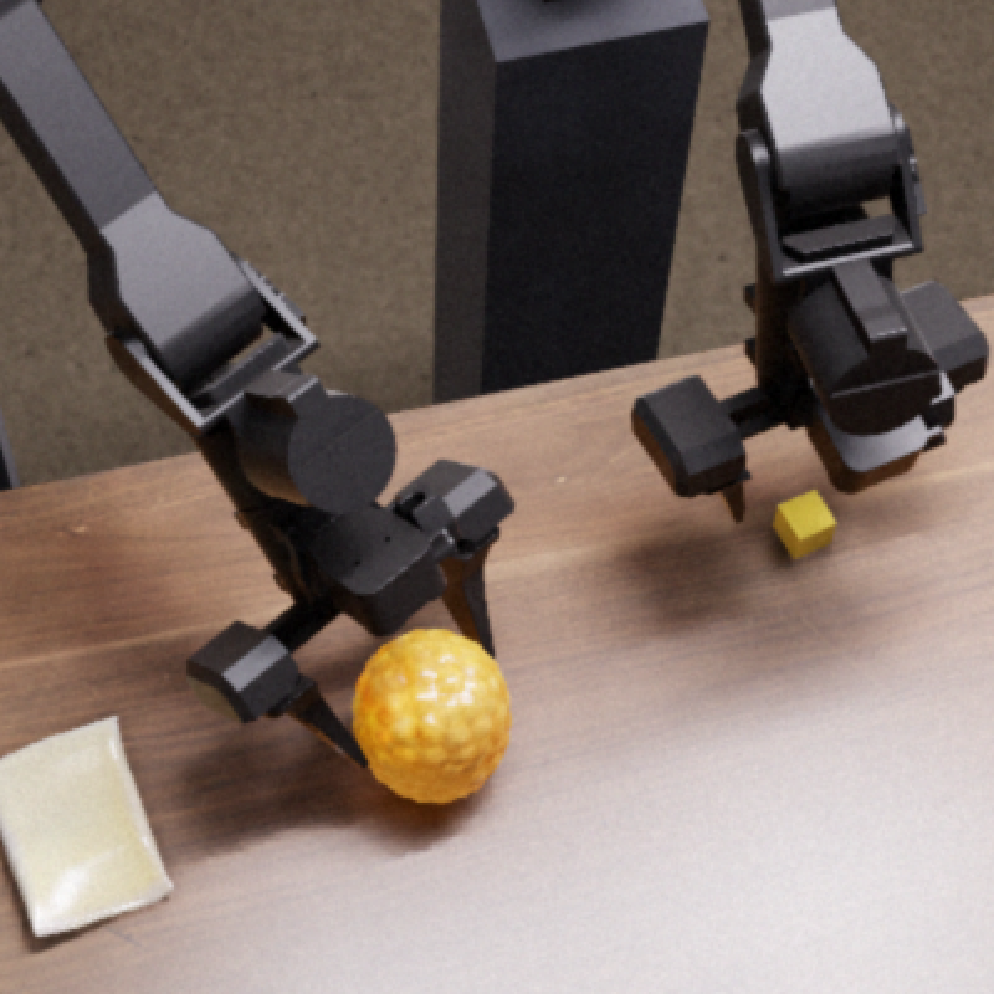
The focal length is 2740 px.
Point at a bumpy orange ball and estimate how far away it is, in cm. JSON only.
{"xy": [426, 739], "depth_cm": 140.1}
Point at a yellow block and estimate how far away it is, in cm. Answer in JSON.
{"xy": [813, 528], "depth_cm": 153.3}
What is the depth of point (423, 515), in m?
1.35
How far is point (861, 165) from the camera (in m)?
1.30
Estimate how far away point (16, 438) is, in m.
2.58
